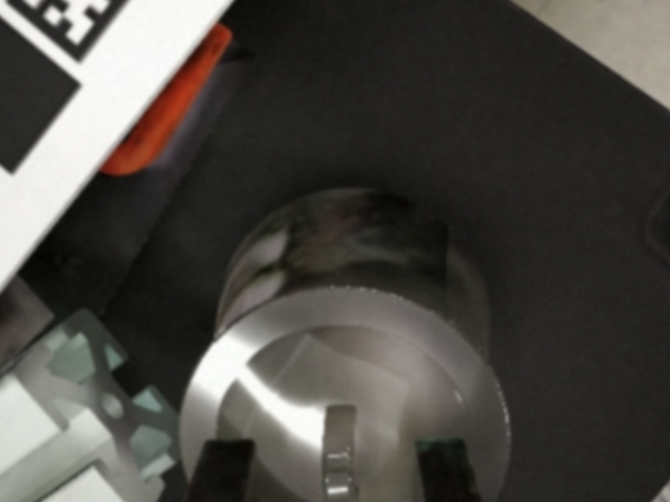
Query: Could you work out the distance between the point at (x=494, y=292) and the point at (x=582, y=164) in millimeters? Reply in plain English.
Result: roughly 36 millimeters
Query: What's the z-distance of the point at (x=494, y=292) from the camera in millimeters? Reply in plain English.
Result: About 211 millimeters from the camera.
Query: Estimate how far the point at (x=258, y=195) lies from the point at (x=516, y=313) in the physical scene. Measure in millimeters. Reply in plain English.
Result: roughly 68 millimeters
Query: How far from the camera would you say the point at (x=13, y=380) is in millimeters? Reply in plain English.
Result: Approximately 167 millimeters.
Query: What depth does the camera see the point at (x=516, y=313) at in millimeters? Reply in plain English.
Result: The depth is 212 millimeters.
